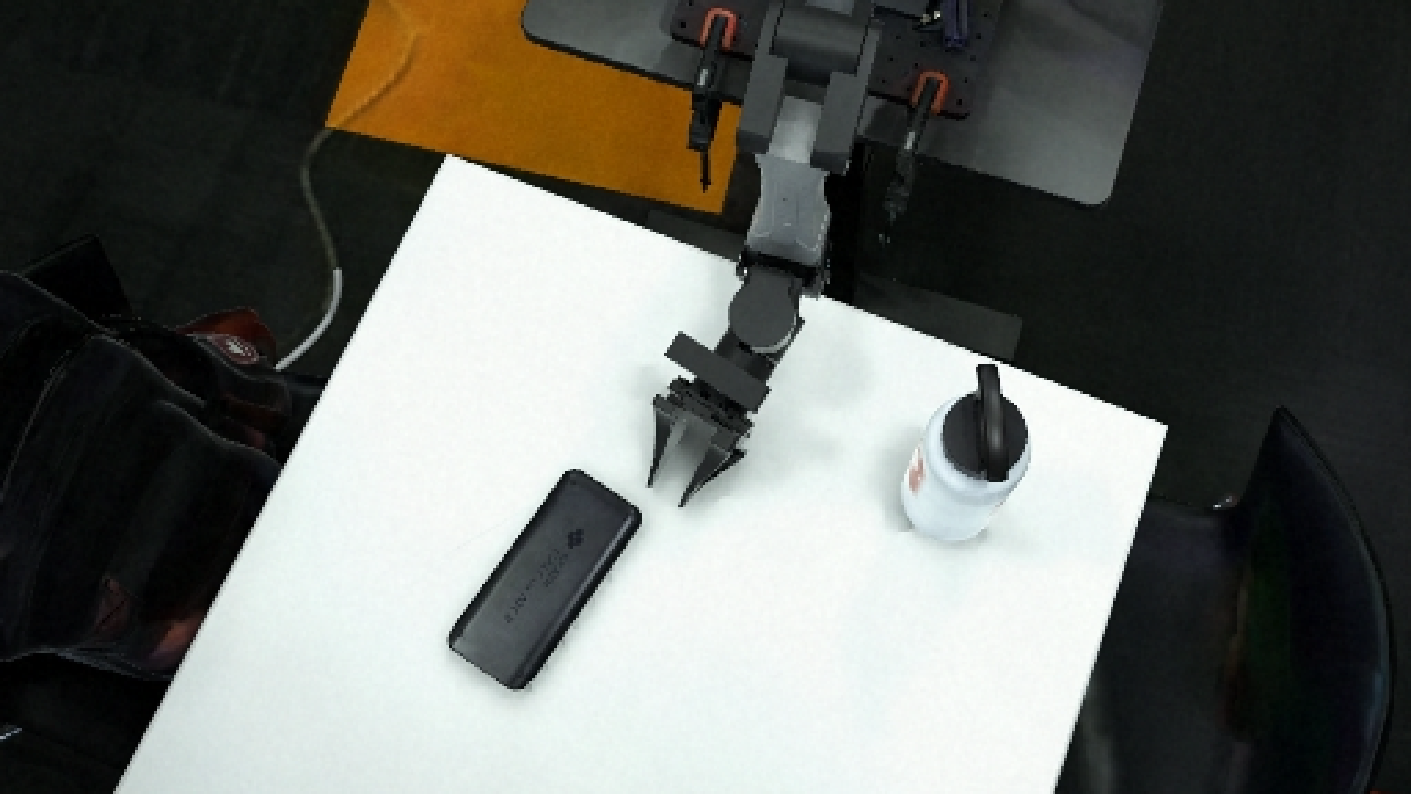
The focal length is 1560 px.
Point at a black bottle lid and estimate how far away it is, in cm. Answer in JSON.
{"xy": [987, 417], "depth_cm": 120.5}
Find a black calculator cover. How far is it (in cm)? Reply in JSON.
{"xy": [571, 572], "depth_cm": 140.3}
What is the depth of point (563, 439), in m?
1.46
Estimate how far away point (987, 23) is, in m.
1.54
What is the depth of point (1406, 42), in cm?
250.8
